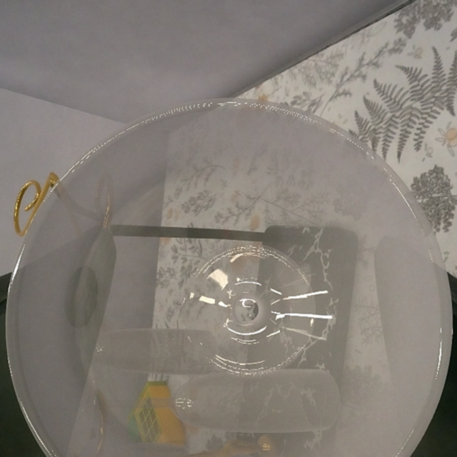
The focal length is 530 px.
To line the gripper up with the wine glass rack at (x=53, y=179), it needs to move 16.0cm left.
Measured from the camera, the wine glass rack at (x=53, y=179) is 41.8cm away.
